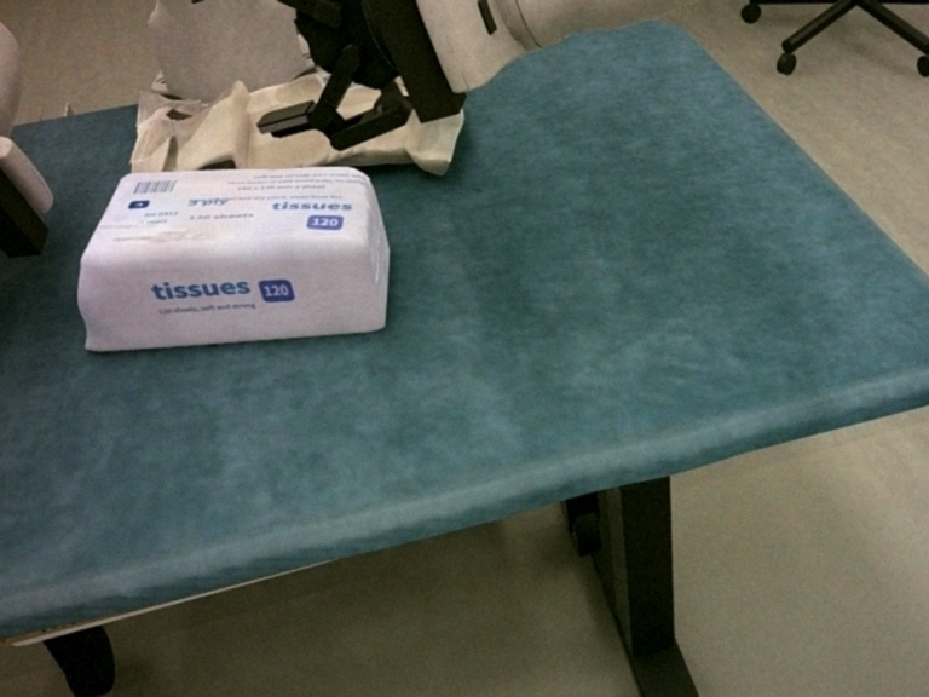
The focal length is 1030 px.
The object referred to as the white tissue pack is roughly 22.2 centimetres long.
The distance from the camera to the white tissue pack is 76.2 centimetres.
